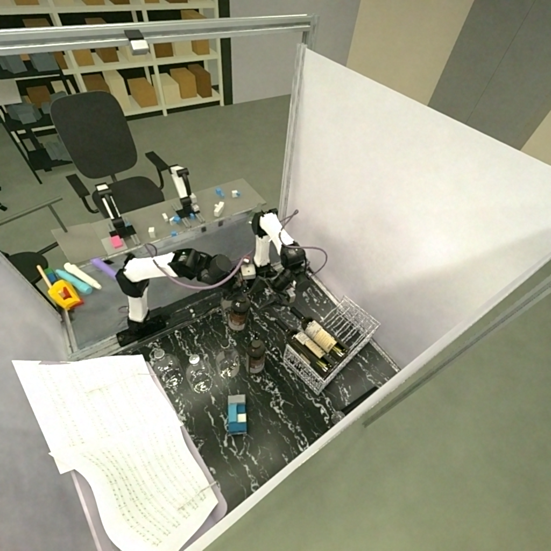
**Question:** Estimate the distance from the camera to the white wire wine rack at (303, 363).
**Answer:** approx. 1139 mm

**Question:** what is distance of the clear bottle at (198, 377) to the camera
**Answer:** approx. 1047 mm

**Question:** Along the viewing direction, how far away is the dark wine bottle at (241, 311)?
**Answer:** approx. 1090 mm

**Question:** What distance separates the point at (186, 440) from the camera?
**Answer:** approx. 675 mm

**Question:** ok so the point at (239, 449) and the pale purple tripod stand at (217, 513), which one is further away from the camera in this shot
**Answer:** the point at (239, 449)

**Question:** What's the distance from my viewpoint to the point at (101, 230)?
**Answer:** approx. 1721 mm

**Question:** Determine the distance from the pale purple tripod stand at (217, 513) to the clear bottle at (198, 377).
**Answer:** approx. 485 mm

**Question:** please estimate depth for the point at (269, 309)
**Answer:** approx. 1430 mm

